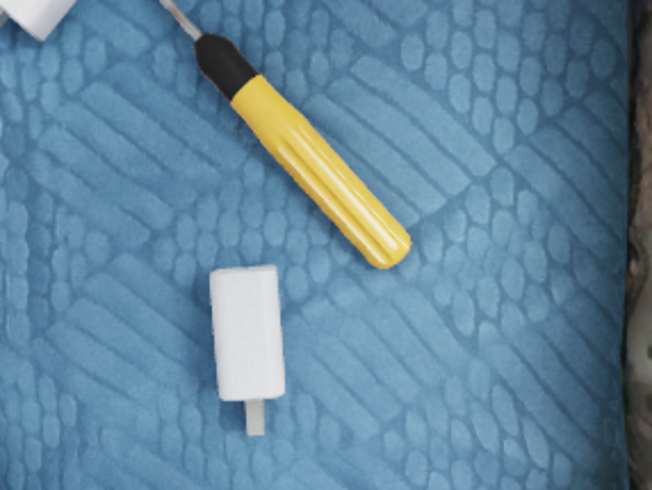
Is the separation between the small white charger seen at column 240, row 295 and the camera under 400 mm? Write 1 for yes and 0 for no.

1

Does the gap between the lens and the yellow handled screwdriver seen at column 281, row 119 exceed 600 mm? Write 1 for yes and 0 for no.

0

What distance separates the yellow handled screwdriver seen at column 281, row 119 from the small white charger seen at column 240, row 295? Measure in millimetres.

68 mm.

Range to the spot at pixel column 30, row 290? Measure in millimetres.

266 mm.

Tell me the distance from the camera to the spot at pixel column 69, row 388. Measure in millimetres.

266 mm.

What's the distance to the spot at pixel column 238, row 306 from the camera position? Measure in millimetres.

238 mm.

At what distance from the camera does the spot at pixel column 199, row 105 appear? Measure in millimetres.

274 mm.

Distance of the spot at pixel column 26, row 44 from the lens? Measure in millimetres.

266 mm.

